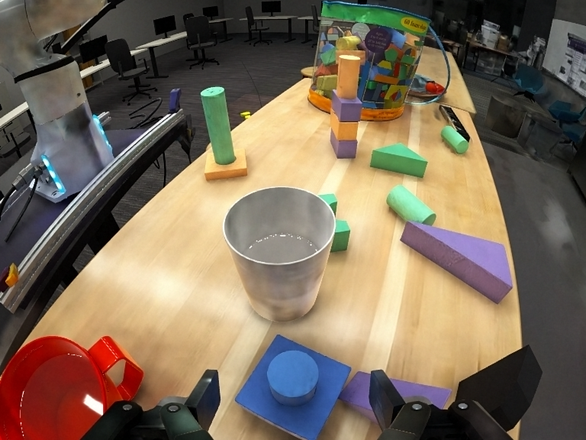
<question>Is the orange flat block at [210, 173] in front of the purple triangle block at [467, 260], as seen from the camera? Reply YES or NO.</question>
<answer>NO</answer>
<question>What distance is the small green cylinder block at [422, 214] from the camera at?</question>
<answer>37.7 cm</answer>
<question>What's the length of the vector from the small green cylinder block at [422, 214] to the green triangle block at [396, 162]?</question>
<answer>15.8 cm</answer>
